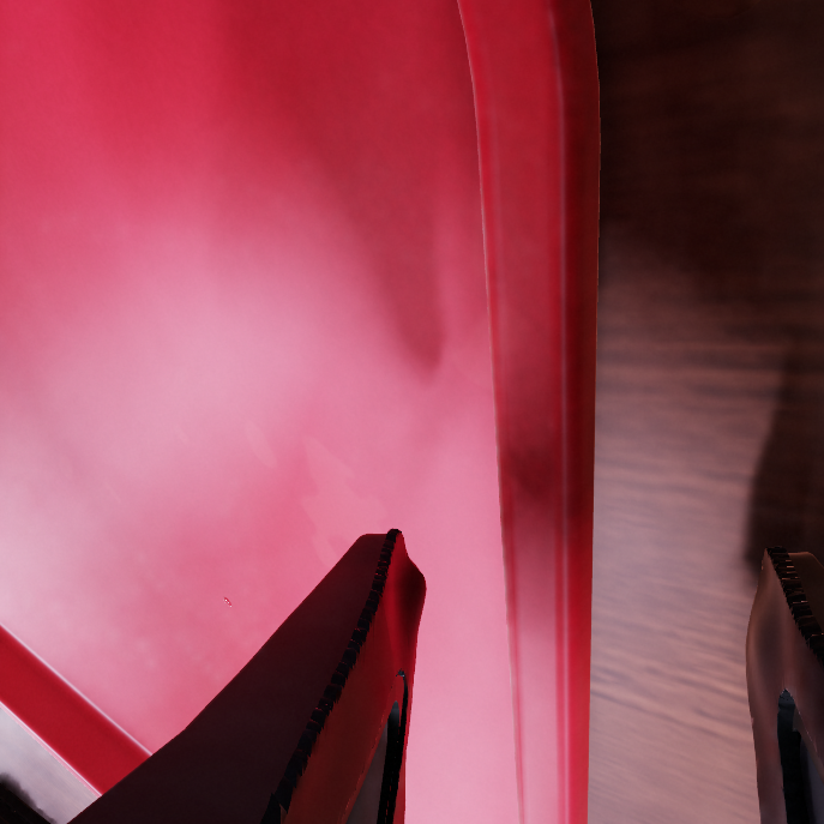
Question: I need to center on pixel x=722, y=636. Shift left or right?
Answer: Relative to the end effector, pixel x=722, y=636 falls on the right.

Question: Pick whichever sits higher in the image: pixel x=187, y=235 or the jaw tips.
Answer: Pixel x=187, y=235 is higher in the image.

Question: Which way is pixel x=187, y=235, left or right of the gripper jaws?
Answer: Pixel x=187, y=235 is positioned to the gripper's left.

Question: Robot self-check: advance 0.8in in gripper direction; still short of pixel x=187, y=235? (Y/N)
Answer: Y

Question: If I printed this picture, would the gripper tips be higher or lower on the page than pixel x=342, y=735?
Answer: The gripper tips are higher in the picture.

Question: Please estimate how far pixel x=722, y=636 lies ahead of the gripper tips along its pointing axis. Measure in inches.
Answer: For the fingertips to be even with pixel x=722, y=636, the arm must advance 0.3in.

